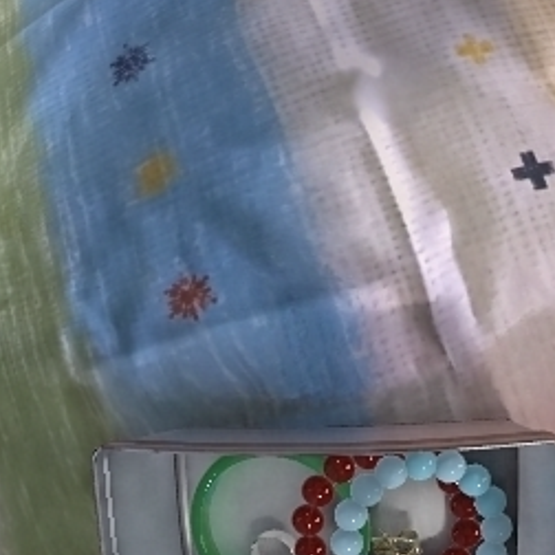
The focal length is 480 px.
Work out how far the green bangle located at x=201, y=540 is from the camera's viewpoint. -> 17.8 cm
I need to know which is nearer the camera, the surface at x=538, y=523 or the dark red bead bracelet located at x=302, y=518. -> The surface at x=538, y=523
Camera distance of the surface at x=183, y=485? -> 19.5 cm
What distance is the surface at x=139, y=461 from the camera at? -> 17.1 cm
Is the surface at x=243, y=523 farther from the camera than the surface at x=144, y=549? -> Yep
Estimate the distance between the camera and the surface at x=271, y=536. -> 17.4 cm
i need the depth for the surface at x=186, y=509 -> 19.3 cm
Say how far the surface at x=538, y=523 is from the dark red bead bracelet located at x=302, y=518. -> 8.6 cm
